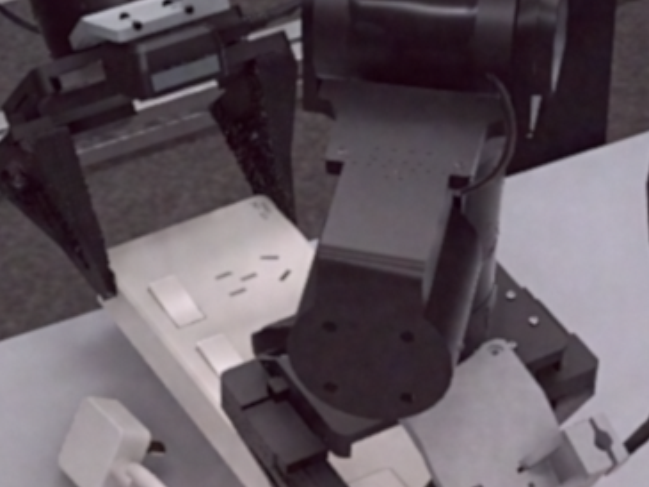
(1) Of the two, point column 123, row 295 and point column 194, row 162, which one is farther back?
1) point column 123, row 295 2) point column 194, row 162
Solution: 2)
(2) Of the two, point column 489, row 420 and point column 121, row 304, which one is farther back?
1) point column 489, row 420 2) point column 121, row 304
Solution: 2)
(3) Of the two, point column 45, row 420 and point column 406, row 127, which one is farther back?
1) point column 406, row 127 2) point column 45, row 420
Solution: 2)
(4) what's the real distance point column 406, row 127 to point column 363, row 397
1) 0.09 meters 2) 0.06 meters
Solution: 1)
